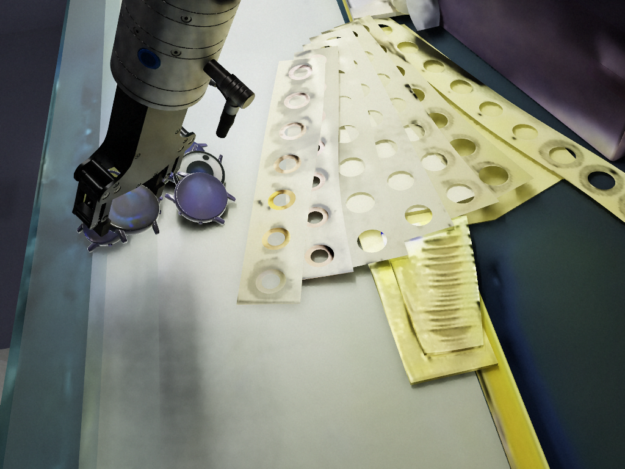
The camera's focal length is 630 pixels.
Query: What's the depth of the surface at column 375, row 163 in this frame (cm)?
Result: about 59.3 centimetres
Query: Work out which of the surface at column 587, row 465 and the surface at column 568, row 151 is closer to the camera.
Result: the surface at column 587, row 465
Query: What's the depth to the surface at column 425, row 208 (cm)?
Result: about 56.0 centimetres
